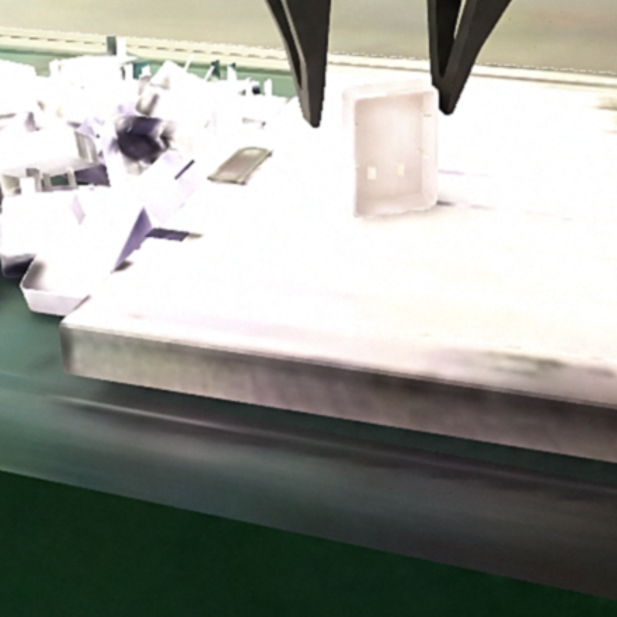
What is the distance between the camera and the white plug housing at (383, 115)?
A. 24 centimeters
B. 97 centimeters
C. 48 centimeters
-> C
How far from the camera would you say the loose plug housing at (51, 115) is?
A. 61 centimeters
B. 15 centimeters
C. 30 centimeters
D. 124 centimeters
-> A
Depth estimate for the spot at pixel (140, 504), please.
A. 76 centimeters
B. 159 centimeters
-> B
